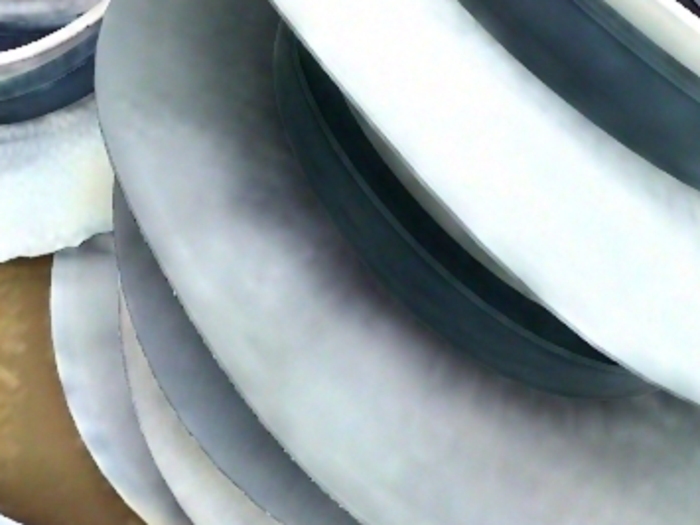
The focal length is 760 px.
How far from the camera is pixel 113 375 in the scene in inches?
4.11

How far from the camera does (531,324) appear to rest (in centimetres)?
6.6

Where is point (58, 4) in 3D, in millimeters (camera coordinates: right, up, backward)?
(-50, 45, -121)

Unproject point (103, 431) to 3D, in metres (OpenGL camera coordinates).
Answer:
(-0.034, -0.024, -0.100)

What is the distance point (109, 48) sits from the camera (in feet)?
0.256

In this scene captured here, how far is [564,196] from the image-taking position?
0.186 ft

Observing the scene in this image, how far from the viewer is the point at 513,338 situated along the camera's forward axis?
0.067 meters

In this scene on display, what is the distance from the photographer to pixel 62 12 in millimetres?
123

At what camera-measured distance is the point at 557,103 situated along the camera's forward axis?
0.063 m

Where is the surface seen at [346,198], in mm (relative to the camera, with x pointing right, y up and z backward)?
(0, 6, -71)

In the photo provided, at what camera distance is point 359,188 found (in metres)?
0.068

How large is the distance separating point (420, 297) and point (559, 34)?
0.087ft

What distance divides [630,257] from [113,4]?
0.201ft

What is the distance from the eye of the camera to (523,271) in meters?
0.050
